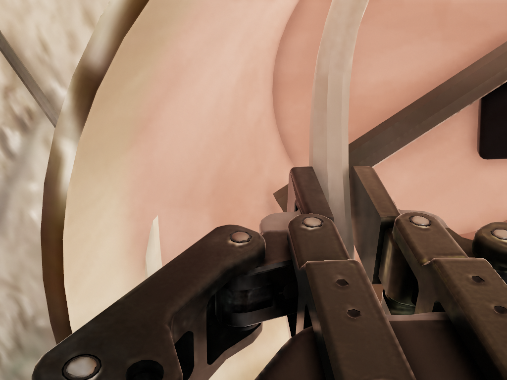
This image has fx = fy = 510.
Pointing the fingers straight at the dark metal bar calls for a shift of 6.4 cm right and 1.4 cm up.
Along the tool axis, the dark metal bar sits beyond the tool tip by 6.8 cm.
